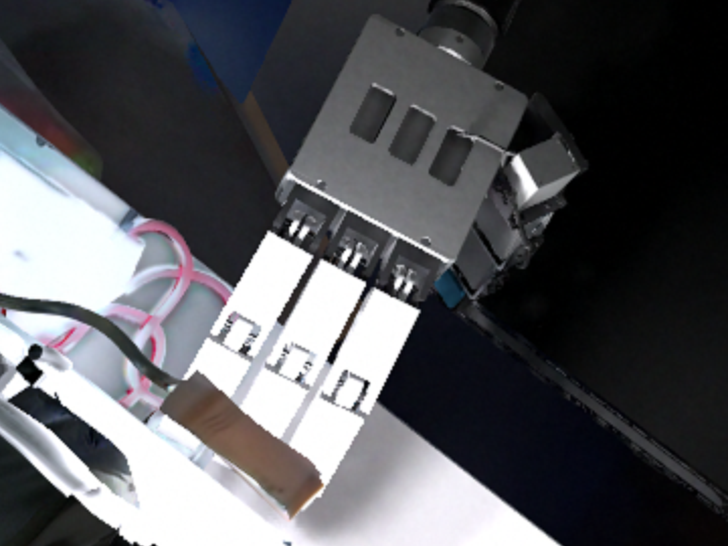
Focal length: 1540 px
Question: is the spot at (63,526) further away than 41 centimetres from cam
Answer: yes

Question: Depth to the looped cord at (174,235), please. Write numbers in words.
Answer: one hundred centimetres

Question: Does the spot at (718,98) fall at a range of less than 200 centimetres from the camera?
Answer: yes

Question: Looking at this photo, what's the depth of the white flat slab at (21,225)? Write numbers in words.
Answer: one hundred one centimetres

